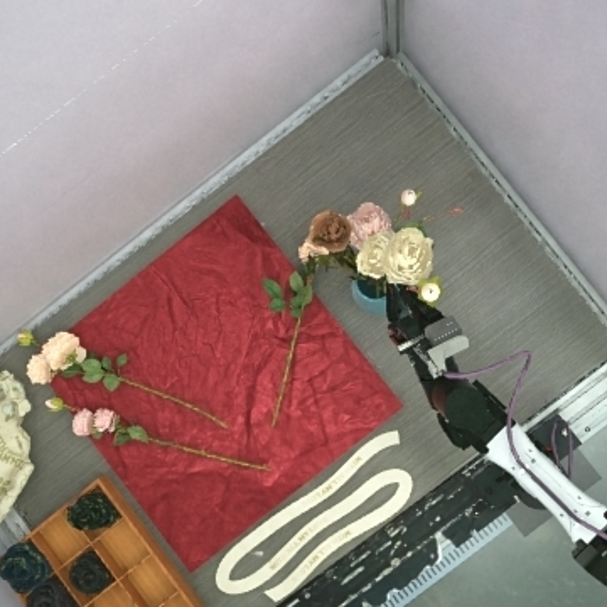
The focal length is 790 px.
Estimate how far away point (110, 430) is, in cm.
150.3
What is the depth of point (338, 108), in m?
1.52
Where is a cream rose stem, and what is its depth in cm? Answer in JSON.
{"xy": [378, 252], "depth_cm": 96.0}
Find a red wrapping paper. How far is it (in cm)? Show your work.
Location: (208, 339)
Opposite edges: (131, 279), (297, 490)
Size in pixels = √((297 - 131)² + (490 - 279)²) = 268 px
Physical size ≈ 52.0 cm
Distance = focal length × physical size / size in pixels = 790 × 52.0 / 268 = 153.3 cm
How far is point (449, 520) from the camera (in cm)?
146.7
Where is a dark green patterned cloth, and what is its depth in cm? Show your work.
Location: (103, 516)
Opposite edges: (74, 527), (110, 500)
Size in pixels = √((110 - 74)² + (527 - 500)²) = 45 px
Physical size ≈ 8.7 cm
Distance = focal length × physical size / size in pixels = 790 × 8.7 / 45 = 152.7 cm
